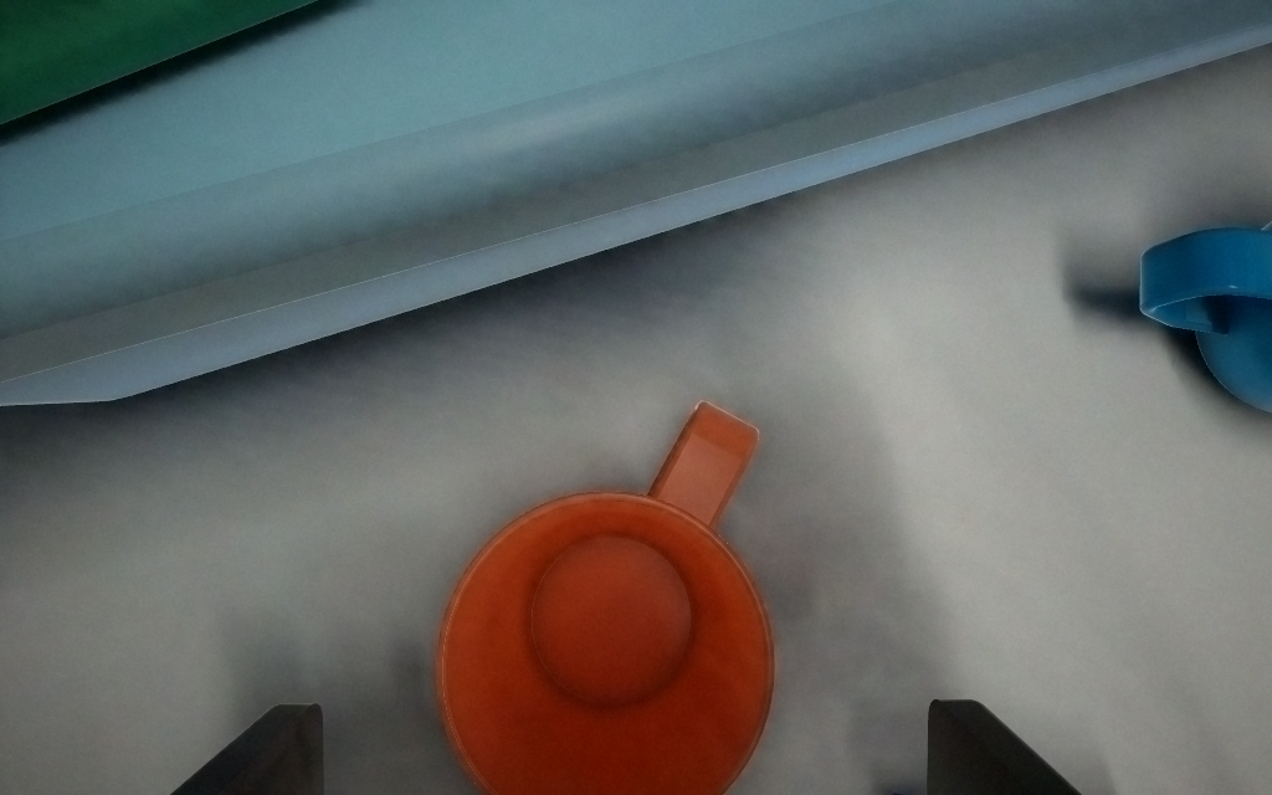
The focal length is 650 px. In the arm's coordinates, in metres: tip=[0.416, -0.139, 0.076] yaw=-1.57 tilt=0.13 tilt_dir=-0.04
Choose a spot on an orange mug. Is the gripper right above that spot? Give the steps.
Orange mug: pixel (601, 678)
Spot straight below the gripper: (629, 660)
Gap right in the picture ≈ -0.006 m
Gap up in the picture ≈ -0.004 m
Picture right, in the arm's axes = (cos(yaw), sin(yaw)) = (cos(-1.57), sin(-1.57)) = (0.001, -1.000)
Picture up, in the arm's axes = (-sin(yaw), cos(yaw)) = (1.000, 0.001)
Move = gap right * picture right + gap up * picture up = -0.006 * (0.001, -1.000) + (-0.004) * (1.000, 0.001) = (-0.004, 0.006) m
New position = tip + move = (0.416, -0.139) + (-0.004, 0.006) = (0.412, -0.133) m
Length of the move = sqrt((-0.004)^2 + 0.006^2) = 0.007 m
Lined up (within 0.02 m)? 0.007 < 0.02, so yes
